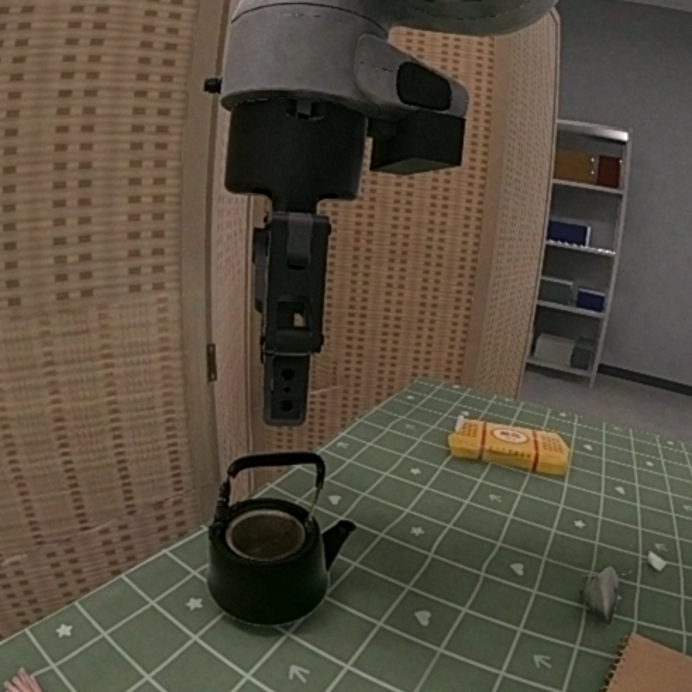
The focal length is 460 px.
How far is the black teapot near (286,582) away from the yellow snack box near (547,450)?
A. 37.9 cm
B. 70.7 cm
A
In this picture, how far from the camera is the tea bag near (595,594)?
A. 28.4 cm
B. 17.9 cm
A
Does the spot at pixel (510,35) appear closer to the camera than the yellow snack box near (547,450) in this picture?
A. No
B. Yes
A
